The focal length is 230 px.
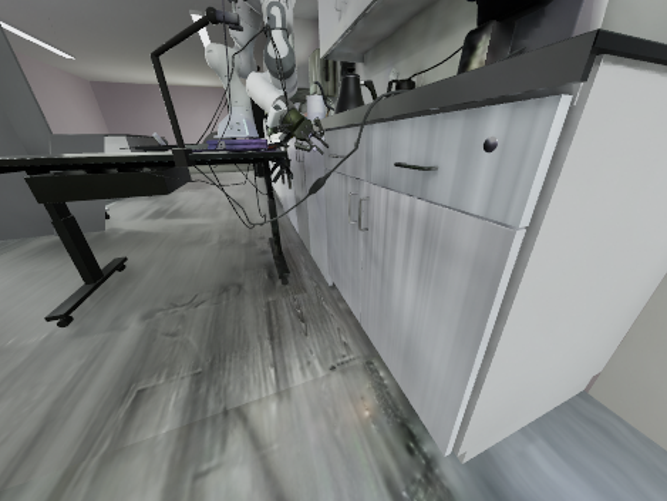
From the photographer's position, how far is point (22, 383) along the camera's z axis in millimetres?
868

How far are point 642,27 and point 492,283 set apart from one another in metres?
0.785

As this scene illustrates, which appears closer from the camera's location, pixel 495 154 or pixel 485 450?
pixel 495 154

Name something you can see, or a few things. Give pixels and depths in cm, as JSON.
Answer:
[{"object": "drawer", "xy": [468, 161], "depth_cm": 34.0}, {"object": "black kettle", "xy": [354, 100], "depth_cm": 91.7}]

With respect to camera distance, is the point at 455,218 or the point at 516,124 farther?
the point at 455,218

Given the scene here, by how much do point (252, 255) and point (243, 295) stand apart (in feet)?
1.665

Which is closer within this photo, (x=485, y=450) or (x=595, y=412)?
(x=485, y=450)

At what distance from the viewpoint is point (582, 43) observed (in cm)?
19.6

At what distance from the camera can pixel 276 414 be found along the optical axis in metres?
0.733

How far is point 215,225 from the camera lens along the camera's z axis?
239.5 cm

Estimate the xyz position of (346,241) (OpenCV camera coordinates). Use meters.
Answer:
(0.055, -0.041, 0.913)

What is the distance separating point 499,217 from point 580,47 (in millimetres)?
181

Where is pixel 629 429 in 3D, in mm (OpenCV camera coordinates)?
(860, 515, 650)

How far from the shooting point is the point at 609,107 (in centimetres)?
24.1

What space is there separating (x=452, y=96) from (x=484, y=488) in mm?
862

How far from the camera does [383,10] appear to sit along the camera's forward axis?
1.079 meters

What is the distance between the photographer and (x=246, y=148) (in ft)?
3.840

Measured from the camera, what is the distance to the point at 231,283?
55.20 inches
